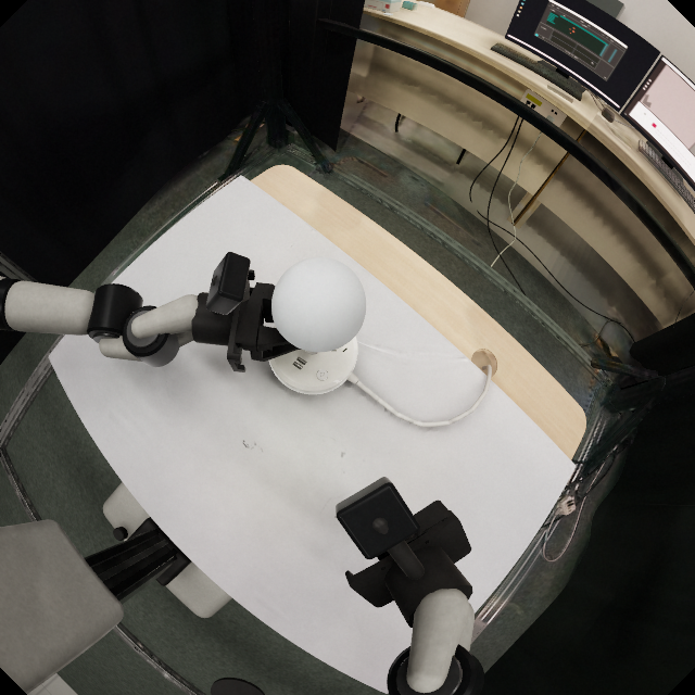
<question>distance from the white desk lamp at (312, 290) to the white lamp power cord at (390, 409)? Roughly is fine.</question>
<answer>The distance from the white desk lamp at (312, 290) to the white lamp power cord at (390, 409) is 9 inches.</answer>
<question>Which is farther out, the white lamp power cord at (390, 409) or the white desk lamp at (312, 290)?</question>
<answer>Between the white lamp power cord at (390, 409) and the white desk lamp at (312, 290), the greater distance from the camera belongs to the white lamp power cord.</answer>
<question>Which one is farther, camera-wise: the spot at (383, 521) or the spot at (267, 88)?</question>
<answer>As for the spot at (383, 521) and the spot at (267, 88), the farther away is the spot at (267, 88).</answer>
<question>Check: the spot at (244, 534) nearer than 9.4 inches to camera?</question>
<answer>No</answer>
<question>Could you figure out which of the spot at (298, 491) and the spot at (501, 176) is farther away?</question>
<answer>Out of the spot at (298, 491) and the spot at (501, 176), the one further from the camera is the spot at (501, 176).</answer>
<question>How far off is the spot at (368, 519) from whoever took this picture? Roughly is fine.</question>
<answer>From the lens, the spot at (368, 519) is about 7 inches away.</answer>
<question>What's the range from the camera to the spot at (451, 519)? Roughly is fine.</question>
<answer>In camera coordinates, the spot at (451, 519) has a depth of 9 inches.</answer>
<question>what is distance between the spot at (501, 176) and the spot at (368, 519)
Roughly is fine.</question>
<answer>The segment joining the spot at (501, 176) and the spot at (368, 519) has a length of 74 inches.</answer>
